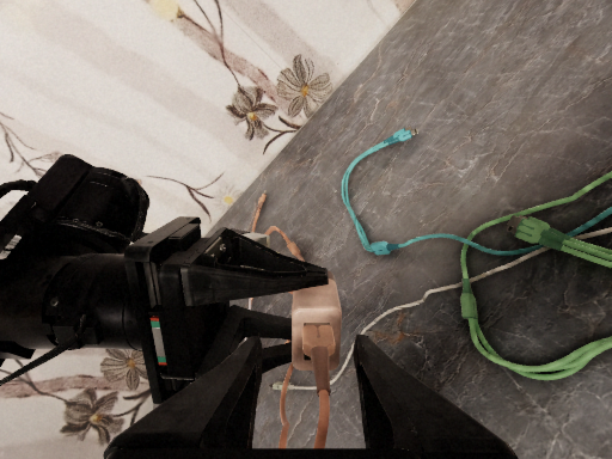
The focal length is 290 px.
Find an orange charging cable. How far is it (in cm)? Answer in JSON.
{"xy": [320, 434], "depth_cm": 10.1}
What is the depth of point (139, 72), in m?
0.47
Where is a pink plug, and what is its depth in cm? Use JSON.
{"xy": [313, 348], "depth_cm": 13.1}
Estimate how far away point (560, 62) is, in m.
0.27
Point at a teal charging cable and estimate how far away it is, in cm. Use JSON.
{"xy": [385, 246], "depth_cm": 30.7}
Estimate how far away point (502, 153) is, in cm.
27.8
